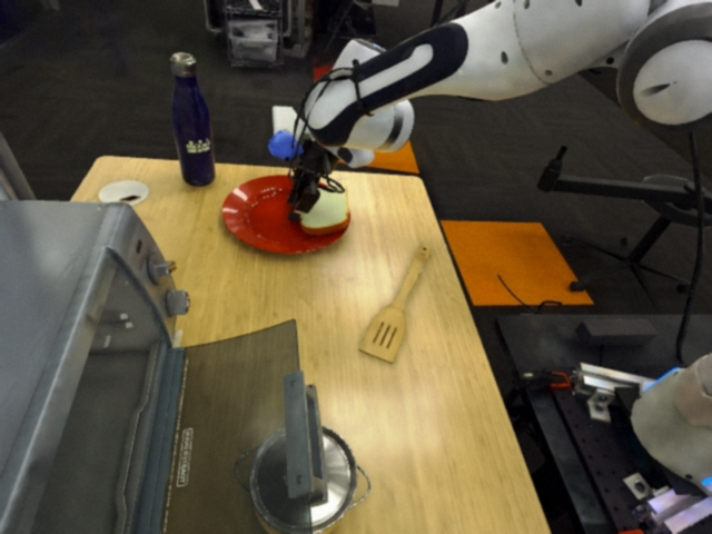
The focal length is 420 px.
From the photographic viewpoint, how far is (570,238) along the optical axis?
7.506ft

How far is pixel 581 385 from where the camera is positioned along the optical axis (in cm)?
73.5

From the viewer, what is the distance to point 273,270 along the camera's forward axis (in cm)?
77.0

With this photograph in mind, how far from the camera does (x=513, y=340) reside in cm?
84.6

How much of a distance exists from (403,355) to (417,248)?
0.882 feet

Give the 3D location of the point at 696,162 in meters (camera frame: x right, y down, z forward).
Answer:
(0.525, -0.160, 0.653)

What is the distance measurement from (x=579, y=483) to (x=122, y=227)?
0.734 metres

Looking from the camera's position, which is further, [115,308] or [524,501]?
[524,501]

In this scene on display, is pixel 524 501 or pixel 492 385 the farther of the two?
pixel 492 385

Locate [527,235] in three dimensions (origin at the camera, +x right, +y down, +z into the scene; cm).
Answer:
(95.1, -17.5, 234.3)

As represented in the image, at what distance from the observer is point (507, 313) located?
1.906 meters

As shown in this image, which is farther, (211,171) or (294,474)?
(211,171)

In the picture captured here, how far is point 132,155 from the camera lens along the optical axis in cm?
242.9

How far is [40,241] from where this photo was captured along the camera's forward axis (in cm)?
41.2

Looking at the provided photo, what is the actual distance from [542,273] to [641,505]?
1645 mm

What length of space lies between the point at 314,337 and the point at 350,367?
78mm

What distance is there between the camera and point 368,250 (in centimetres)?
84.4
